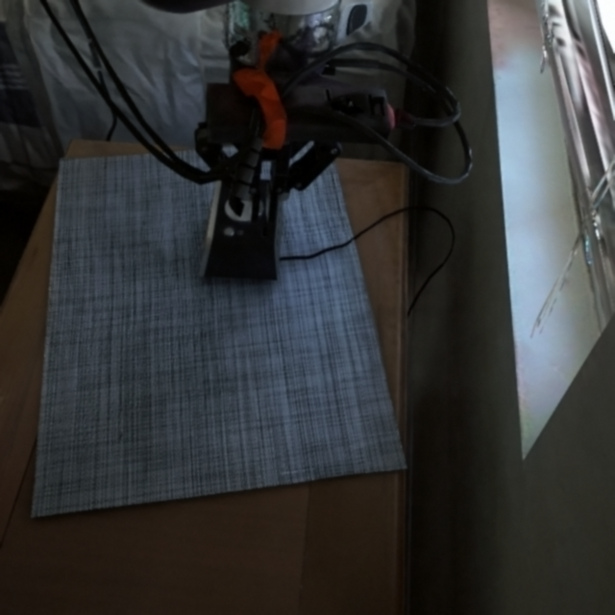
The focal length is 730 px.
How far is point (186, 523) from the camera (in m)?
0.631
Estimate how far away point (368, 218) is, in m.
0.838
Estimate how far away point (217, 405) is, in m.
0.696
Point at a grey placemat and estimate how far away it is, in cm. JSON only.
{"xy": [256, 391], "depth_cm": 70.5}
